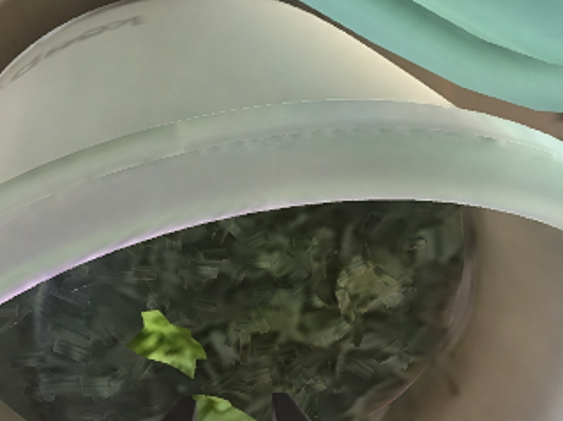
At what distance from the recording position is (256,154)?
59 mm

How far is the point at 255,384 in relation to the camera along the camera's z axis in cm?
16.8

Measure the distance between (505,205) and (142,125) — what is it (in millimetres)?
45

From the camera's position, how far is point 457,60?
43 millimetres

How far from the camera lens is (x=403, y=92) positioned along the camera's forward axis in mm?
95

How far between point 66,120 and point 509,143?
60 mm

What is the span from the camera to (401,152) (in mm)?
63

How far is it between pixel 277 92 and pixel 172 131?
0.03 metres

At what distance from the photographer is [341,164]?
0.06 m

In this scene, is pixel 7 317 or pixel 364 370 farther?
pixel 364 370

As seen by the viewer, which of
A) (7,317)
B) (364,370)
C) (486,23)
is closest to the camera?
(486,23)

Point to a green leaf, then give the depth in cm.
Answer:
[219,411], 10.6 cm

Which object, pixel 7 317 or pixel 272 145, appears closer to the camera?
pixel 272 145

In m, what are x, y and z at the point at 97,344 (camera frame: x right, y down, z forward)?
(-0.046, 0.034, 0.156)

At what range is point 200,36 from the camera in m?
0.11

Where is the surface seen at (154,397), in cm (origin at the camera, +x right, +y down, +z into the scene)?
(-3.4, 5.0, 16.6)

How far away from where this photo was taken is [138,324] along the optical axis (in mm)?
155
